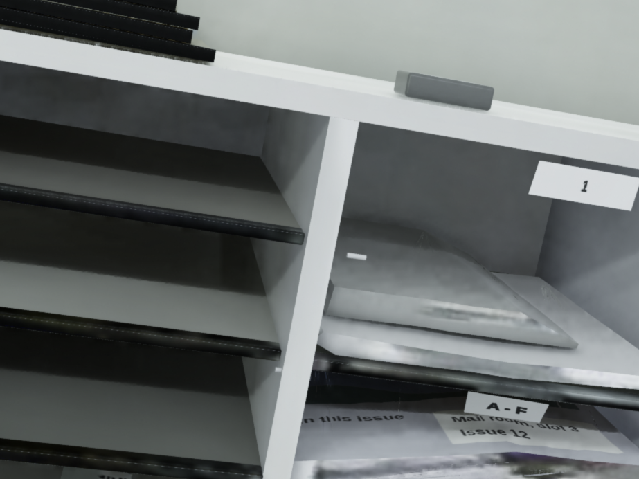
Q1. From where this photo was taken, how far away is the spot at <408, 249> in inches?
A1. It's roughly 27.6 inches from the lens.

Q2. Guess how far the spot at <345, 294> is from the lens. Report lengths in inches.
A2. 21.9 inches.

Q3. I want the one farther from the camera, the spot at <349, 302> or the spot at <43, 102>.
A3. The spot at <43, 102> is further away.

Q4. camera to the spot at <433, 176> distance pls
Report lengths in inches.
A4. The depth is 32.0 inches.

